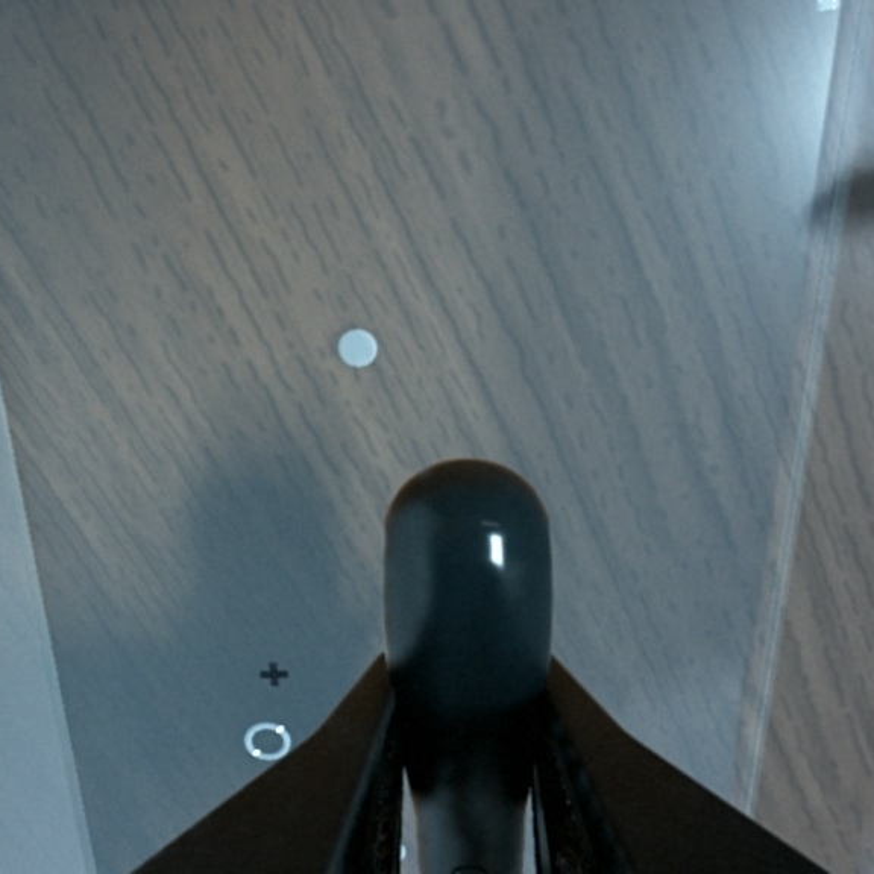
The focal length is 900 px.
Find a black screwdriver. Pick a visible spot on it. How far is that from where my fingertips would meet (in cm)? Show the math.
Where the fingertips would meet: pixel (465, 685), depth ≈ 14.1 cm
Black screwdriver: pixel (434, 589), depth ≈ 10.7 cm
Ahead = object depth - fingertip depth = 10.7 - 14.1 = -3.4 cm
Right of the fingertips ≈ -0.4 cm
Down from the fingertips ≈ -2.1 cm
Straight-line distance = sqrt(ahead^2 + right^2 + down^2) = sqrt((-3.4)^2 + (-0.4)^2 + (-2.1)^2) = 4.0 cm
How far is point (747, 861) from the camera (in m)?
0.08
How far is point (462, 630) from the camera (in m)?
0.11
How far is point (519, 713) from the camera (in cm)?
11.8
